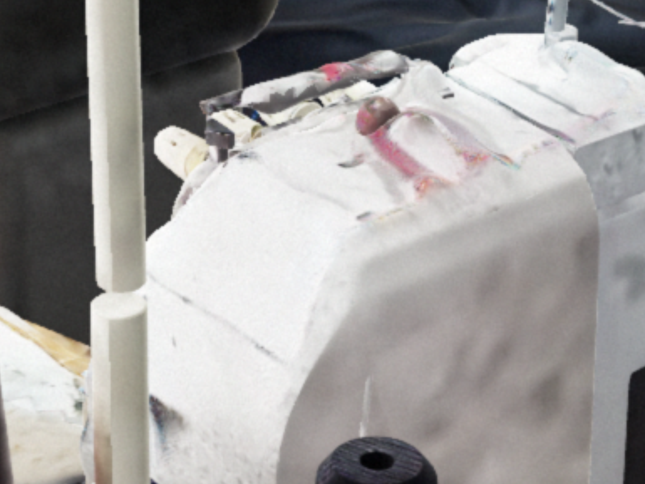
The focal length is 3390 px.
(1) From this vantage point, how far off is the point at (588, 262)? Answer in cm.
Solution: 141
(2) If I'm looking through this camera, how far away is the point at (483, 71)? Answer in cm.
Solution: 146
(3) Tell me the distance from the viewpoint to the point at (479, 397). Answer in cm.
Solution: 140
